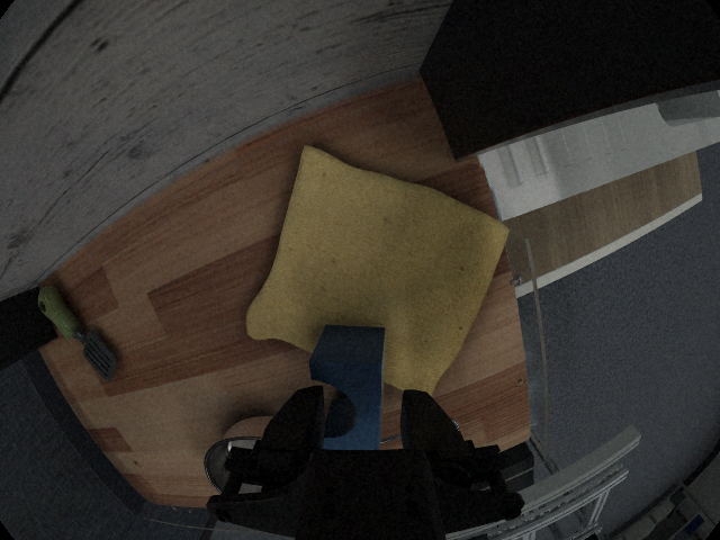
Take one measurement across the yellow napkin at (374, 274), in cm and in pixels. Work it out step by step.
Real size ≈ 10.5 cm
Edges: (279, 241), (479, 311)
Apparent size = sqrt((479 - 279)^2 + (311 - 241)^2) = 212 px
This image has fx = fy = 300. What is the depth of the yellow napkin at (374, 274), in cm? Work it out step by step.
Distance = focal length * real size / apparent size = 300 * 10.5 / 212 = 14.9 cm
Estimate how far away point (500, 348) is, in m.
0.160
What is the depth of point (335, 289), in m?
0.144
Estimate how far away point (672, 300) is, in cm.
79.9
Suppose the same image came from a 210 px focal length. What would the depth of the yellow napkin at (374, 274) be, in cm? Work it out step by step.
Distance = focal length * real size / apparent size = 210 * 10.5 / 212 = 10.4 cm
